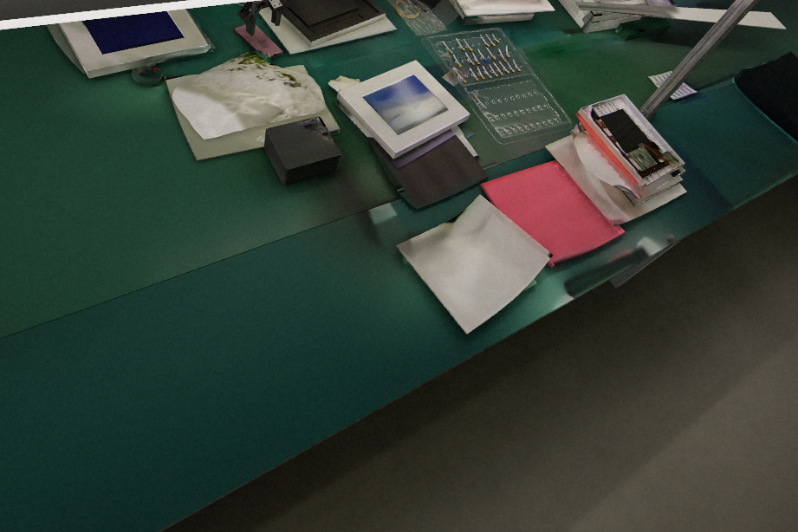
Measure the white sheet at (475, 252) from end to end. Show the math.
True span ≈ 25.9 cm
Opposite edges: (449, 220), (513, 299)
Span in the image = √((513 − 449)² + (299 − 220)²) = 102 px
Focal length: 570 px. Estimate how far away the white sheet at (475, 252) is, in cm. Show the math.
Distance = focal length × true span / span in the image = 570 × 25.9 / 102 = 144.7 cm
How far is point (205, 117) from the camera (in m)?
1.41
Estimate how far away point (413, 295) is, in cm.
134.6
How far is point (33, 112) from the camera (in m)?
1.30
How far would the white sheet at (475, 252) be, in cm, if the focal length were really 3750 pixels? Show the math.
Distance = focal length × true span / span in the image = 3750 × 25.9 / 102 = 952.2 cm
